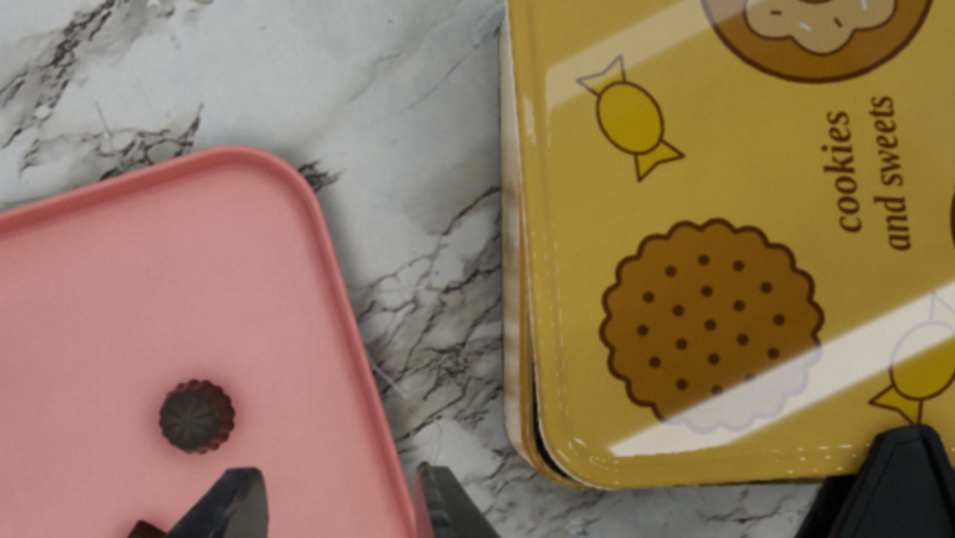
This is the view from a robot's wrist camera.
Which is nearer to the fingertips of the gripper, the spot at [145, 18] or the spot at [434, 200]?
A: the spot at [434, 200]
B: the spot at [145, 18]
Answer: A: the spot at [434, 200]
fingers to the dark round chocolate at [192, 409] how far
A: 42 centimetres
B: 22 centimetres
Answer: B: 22 centimetres
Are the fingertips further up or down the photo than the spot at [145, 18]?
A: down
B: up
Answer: A: down
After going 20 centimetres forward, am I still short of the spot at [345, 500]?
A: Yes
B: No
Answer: B: No
